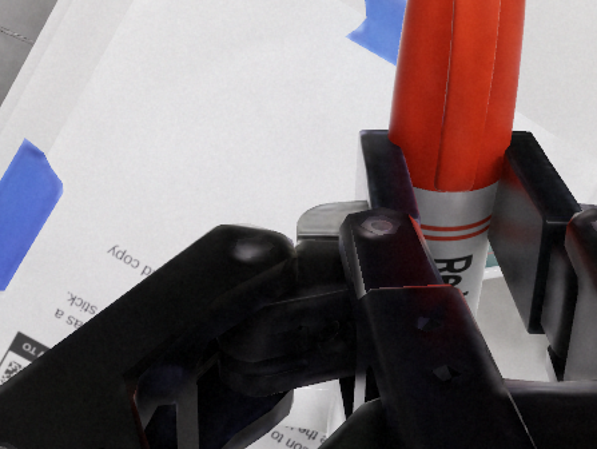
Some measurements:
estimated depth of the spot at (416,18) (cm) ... 14.2
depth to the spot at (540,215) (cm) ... 13.8
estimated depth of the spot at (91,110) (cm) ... 34.7
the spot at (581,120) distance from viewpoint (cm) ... 35.1
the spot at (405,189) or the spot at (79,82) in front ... spot at (405,189)
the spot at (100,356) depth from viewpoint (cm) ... 10.0
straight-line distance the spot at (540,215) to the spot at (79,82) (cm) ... 24.6
